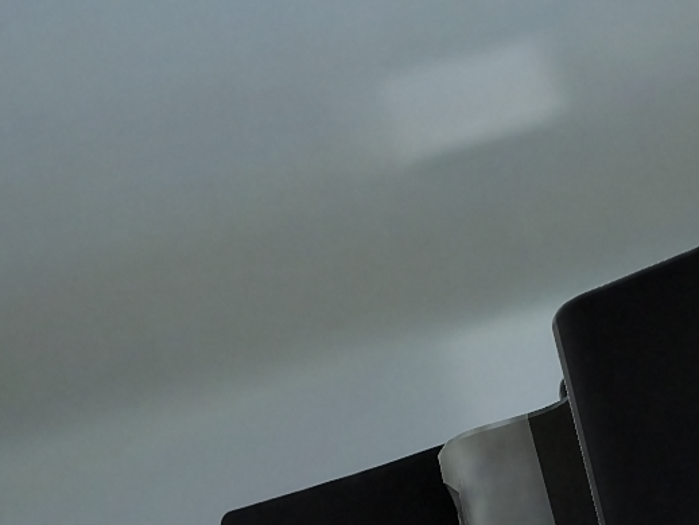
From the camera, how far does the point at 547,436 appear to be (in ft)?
1.517

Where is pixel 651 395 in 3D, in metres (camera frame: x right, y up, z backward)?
(0.028, -0.012, -0.444)

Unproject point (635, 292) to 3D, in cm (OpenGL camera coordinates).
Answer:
(2.7, -0.3, -44.7)

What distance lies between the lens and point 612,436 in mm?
445

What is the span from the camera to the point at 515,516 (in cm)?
46.2

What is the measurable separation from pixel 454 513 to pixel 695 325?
0.147ft

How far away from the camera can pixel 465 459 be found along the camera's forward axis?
1.526 feet

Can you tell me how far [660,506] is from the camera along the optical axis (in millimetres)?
441

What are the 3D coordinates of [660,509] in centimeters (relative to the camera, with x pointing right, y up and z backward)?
(2.9, -2.3, -44.1)

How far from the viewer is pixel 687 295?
444mm

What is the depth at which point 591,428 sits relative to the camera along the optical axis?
447 millimetres

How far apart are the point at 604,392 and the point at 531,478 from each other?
19 mm

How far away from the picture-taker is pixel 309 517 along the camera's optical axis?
0.481m

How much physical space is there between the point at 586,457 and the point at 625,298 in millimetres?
16

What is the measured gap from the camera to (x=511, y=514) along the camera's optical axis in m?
0.462
